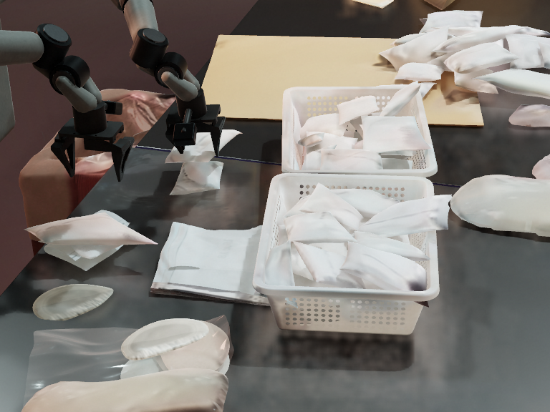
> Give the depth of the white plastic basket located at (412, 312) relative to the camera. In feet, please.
Around 6.3 feet.
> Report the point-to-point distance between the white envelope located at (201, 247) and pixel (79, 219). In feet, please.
Around 0.8 feet.
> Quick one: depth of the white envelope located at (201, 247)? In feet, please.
Around 7.1 feet.
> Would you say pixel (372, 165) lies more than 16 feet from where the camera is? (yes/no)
No.
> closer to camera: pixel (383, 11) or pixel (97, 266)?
Pixel (97, 266).
